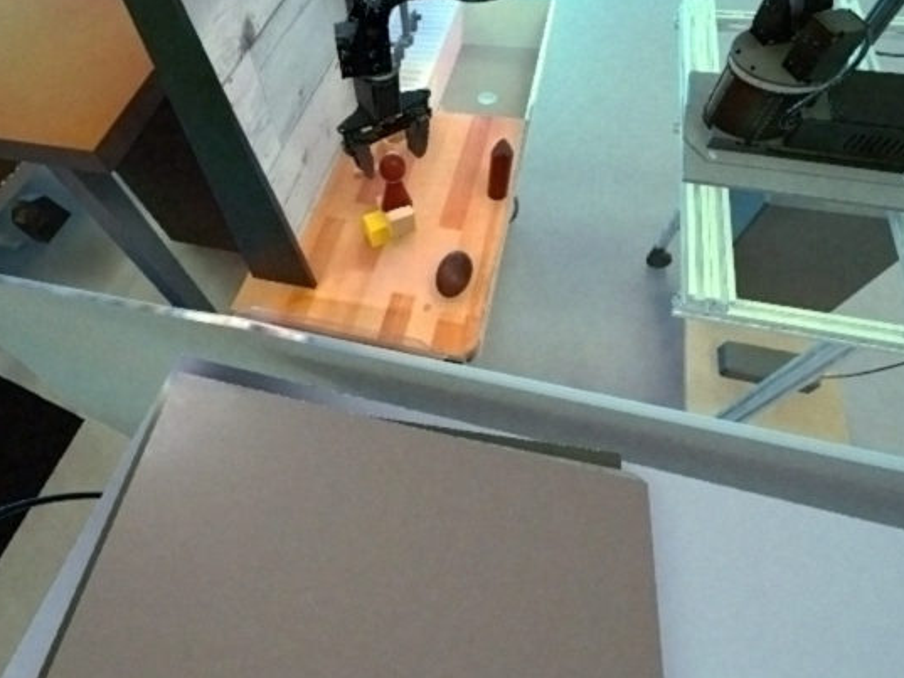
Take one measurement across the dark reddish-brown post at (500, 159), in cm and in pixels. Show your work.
Real size ≈ 7.7 cm
Edges: (496, 199), (503, 137)
Apparent size = √((503 − 496)² + (199 − 137)²) = 62 px
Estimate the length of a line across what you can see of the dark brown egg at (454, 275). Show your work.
Real size ≈ 5.3 cm
Edges: (454, 250), (454, 297)
Apparent size = 297 − 250 = 47 px
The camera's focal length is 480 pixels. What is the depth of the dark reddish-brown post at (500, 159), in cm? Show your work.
Depth = focal length × real size / apparent size = 480 × 7.7 / 62 = 59.6 cm
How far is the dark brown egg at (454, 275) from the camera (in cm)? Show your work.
Depth = focal length × real size / apparent size = 480 × 5.3 / 47 = 54.1 cm
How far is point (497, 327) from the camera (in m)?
1.13
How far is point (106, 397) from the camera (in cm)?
79.3
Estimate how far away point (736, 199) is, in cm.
81.0
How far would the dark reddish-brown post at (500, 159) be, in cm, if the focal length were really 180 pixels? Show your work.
Depth = focal length × real size / apparent size = 180 × 7.7 / 62 = 22.4 cm
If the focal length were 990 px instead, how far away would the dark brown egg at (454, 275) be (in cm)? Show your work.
Depth = focal length × real size / apparent size = 990 × 5.3 / 47 = 111.6 cm
